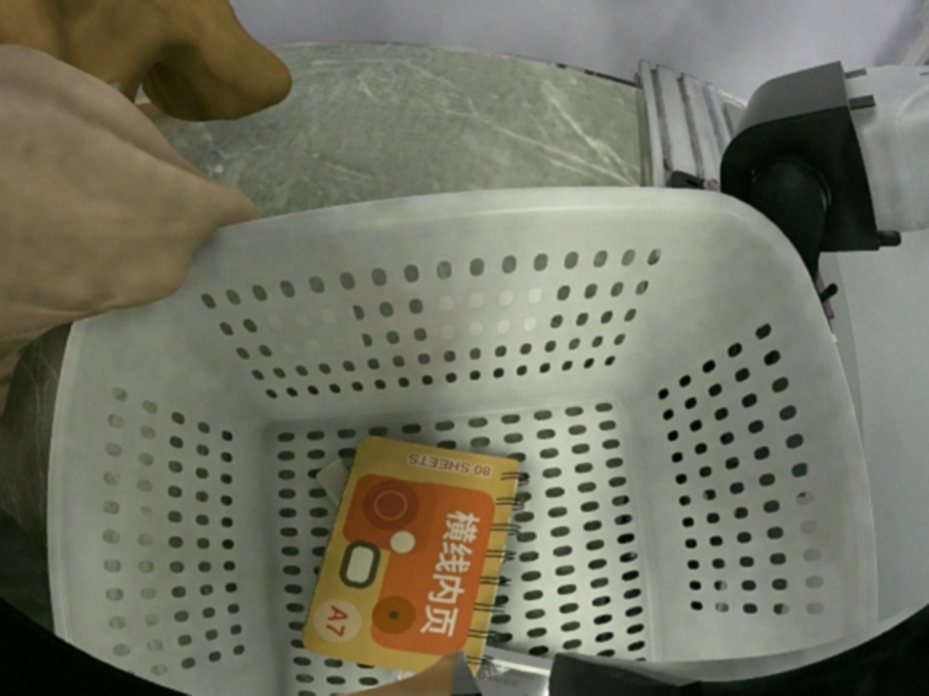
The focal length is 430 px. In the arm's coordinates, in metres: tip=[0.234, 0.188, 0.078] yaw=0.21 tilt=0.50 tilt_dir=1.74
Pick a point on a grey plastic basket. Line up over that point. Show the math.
Grey plastic basket: pixel (729, 300)
Spot straight below the gripper: (487, 583)
Error right in the image ≈ 0.090 m
Error up in the image ≈ 0.100 m
Image right, in the arm's axes = (cos(yaw), sin(yaw)) = (cos(0.21), sin(0.21)) = (0.978, 0.208)
Image up, in the arm's axes = (-sin(yaw), cos(yaw)) = (-0.208, 0.978)
Move = error right · image right + error up · image up = 0.090 · (0.978, 0.208) + 0.100 · (-0.208, 0.978) = (0.067, 0.117) m
Goal = tip + move = (0.234, 0.188) + (0.067, 0.117) = (0.301, 0.305) m
Length of the move = √(0.067² + 0.117²) = 0.135 m
Lined up already (within 0.02 m)? 0.135 ≥ 0.02, so no
